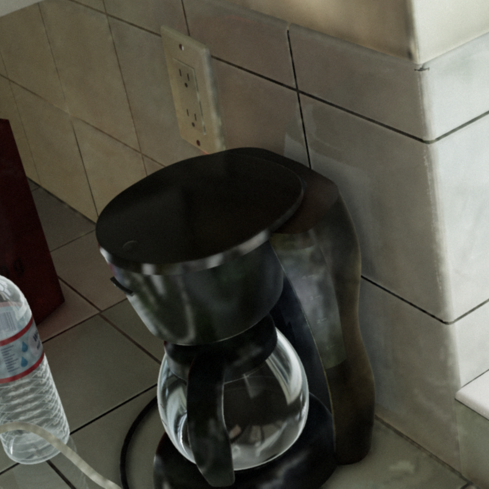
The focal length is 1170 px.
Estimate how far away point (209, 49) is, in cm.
98.7
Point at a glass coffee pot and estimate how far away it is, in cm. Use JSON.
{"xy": [215, 420], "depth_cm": 85.3}
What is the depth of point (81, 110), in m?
1.290
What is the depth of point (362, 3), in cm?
79.1
